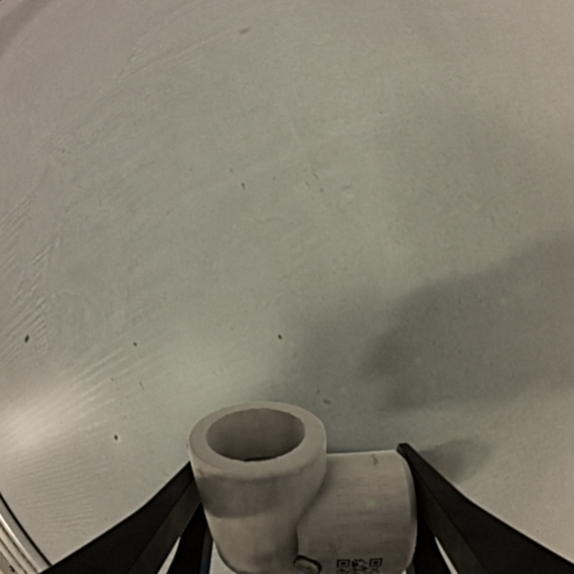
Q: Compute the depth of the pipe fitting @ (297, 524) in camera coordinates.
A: Somewhere near 6.0 cm.
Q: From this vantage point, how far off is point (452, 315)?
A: Looks like 12.6 cm.
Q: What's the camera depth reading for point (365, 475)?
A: 6.7 cm, roughly.
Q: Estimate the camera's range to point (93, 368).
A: Roughly 13.9 cm.
